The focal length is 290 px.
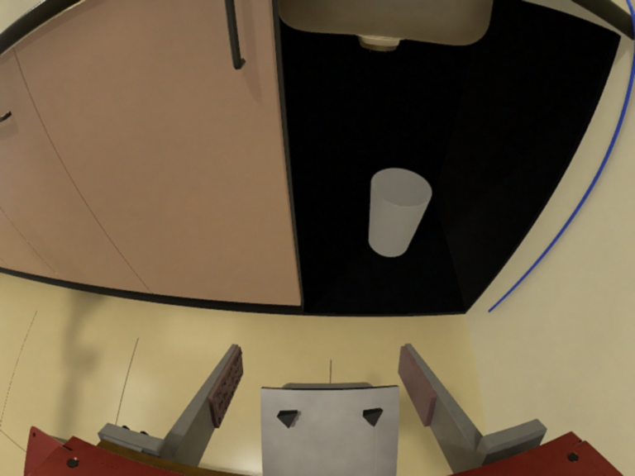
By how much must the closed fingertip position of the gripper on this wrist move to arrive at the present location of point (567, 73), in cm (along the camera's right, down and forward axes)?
(44.4, -36.7, 16.1)

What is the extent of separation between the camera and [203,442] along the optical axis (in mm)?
94

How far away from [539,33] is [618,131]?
0.283 metres

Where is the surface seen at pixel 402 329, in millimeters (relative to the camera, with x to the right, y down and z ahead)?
(244, 264, 788)

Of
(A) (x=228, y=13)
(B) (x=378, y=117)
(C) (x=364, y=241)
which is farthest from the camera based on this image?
(C) (x=364, y=241)

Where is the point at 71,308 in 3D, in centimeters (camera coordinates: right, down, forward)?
(-93.4, 26.8, 80.5)

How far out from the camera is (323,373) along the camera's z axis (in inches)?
28.01

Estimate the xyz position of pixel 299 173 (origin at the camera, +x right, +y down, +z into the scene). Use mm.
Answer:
(-67, -242, 1079)

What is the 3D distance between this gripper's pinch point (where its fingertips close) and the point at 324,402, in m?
0.120

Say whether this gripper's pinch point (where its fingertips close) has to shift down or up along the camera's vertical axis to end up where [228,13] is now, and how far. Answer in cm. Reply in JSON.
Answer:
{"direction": "up", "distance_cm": 30.9}

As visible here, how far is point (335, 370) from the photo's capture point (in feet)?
2.347

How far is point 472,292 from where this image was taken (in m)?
0.758

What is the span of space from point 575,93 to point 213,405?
624 mm

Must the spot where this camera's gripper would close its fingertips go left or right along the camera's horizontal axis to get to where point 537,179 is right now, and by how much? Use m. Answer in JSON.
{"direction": "right", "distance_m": 0.446}

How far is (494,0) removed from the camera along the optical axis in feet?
1.566

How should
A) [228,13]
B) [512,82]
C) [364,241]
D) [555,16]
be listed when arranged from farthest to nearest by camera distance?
[364,241]
[512,82]
[555,16]
[228,13]

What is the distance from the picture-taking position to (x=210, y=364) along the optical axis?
2.362ft

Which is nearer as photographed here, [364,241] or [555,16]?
[555,16]

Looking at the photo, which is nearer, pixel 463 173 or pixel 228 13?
pixel 228 13

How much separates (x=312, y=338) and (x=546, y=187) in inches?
26.96

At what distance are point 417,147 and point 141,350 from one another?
1138 millimetres

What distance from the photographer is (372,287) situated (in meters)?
0.860

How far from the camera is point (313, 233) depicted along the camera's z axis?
3.309 feet

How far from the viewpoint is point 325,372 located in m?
0.713

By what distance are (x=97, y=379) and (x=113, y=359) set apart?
3.65 inches

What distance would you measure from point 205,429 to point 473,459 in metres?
0.105

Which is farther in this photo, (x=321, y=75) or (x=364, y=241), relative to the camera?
(x=364, y=241)
